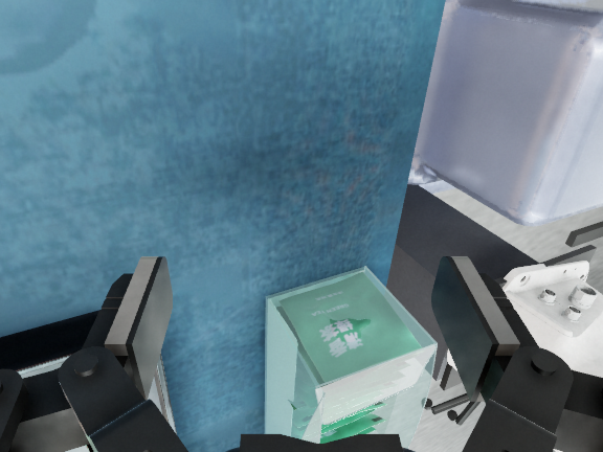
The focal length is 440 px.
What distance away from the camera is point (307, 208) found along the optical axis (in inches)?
12.82

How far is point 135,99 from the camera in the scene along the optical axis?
230mm

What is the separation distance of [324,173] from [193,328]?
15.2cm

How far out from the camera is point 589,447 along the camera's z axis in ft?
0.33

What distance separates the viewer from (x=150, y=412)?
82mm

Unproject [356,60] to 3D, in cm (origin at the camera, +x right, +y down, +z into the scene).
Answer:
(3.4, -10.5, 28.2)

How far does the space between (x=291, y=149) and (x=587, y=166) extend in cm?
31.8

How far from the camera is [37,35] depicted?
19.5 centimetres

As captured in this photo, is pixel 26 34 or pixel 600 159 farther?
pixel 600 159

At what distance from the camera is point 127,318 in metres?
0.11

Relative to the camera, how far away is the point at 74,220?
24.6 centimetres

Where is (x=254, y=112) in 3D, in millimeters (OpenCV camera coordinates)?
(-29, -69, 267)

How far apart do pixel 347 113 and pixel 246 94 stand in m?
0.07

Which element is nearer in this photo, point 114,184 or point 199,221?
point 114,184

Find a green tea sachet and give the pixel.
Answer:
[353,333]

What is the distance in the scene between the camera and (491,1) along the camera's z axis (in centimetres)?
45.4

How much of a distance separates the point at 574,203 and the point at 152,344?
47.3 cm

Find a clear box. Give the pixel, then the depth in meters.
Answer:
(302, 356), 0.301 meters

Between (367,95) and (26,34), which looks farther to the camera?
(367,95)
